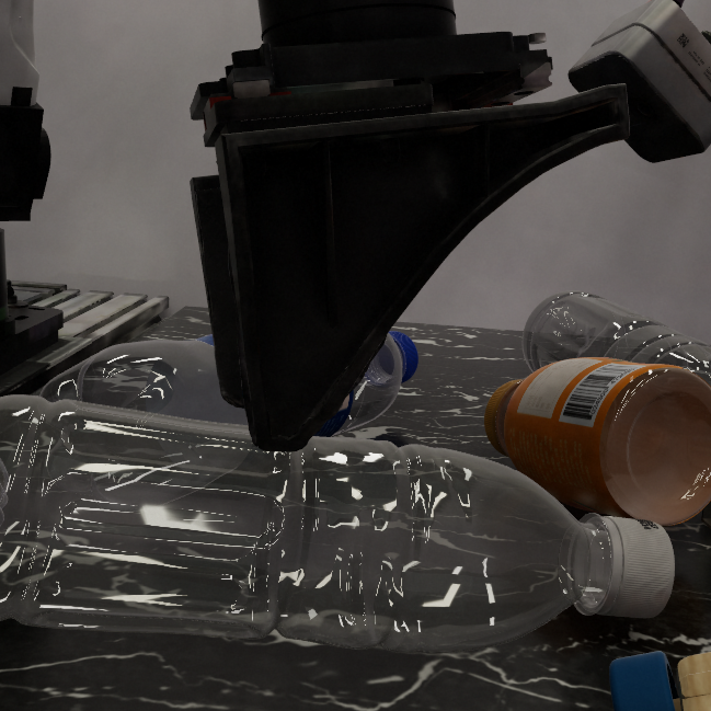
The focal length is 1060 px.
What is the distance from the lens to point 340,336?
267 millimetres

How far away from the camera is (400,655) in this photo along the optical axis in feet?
1.069

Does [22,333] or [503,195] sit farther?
[22,333]

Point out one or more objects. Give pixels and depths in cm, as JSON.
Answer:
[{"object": "orange plastic bottle", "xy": [596, 415], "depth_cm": 40.2}, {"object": "clear plastic bottle", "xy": [207, 499], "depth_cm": 28.7}]

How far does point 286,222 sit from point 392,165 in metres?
0.030

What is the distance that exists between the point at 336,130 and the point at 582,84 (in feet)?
0.407

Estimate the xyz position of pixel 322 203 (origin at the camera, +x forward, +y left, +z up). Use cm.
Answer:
(25.0, 0.8, 3.6)

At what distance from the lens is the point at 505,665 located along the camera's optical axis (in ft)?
1.058

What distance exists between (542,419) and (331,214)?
0.208m

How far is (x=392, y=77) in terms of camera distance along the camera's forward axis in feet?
0.916

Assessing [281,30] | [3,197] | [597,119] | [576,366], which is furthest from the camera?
[3,197]

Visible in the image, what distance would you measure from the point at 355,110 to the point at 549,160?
0.049 meters

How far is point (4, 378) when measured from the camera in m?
0.629

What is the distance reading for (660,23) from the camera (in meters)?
0.300

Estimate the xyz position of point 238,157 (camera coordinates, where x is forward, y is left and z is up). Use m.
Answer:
(0.238, 0.026, 0.044)

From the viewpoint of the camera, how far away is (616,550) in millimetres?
326

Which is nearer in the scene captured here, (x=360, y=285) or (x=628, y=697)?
(x=628, y=697)

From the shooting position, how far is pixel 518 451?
1.487ft
